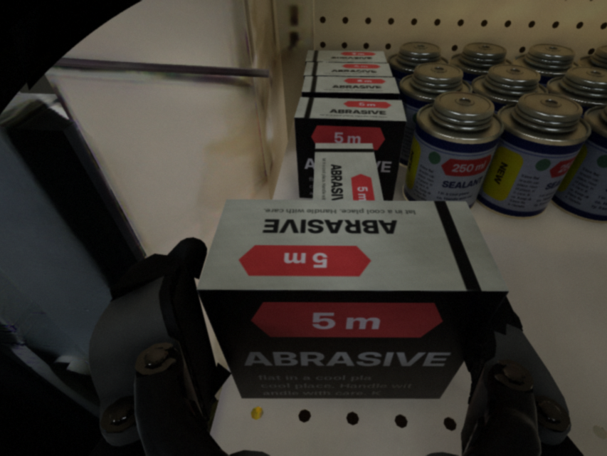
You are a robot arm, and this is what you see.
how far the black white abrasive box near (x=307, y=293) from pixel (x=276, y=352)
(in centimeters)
3.7

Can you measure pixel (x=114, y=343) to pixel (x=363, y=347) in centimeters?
7.5

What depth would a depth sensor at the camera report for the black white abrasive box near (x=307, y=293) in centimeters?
9.6

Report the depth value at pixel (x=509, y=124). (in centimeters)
25.7

